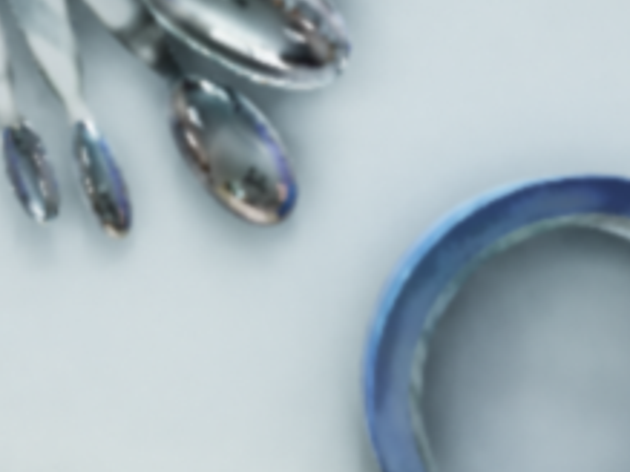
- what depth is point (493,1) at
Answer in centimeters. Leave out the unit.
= 25.5
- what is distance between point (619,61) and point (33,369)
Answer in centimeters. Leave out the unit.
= 15.6
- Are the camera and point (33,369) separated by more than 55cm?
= No
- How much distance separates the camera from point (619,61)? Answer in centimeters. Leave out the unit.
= 25.7
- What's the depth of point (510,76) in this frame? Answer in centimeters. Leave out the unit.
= 25.6
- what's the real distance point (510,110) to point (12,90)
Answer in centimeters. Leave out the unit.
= 11.6
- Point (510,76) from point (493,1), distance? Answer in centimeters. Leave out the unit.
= 1.8
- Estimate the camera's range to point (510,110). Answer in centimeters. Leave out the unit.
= 25.6
